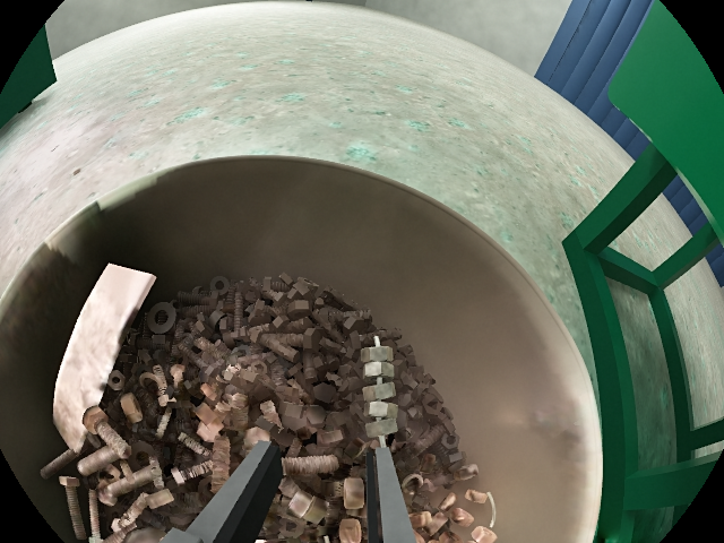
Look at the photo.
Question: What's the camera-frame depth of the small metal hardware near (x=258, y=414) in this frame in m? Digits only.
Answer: 0.125

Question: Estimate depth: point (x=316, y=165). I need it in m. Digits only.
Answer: 0.151

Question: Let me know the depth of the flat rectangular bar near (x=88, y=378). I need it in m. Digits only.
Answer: 0.095

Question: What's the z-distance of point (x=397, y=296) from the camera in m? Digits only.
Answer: 0.183

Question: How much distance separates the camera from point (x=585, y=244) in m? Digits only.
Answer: 0.276

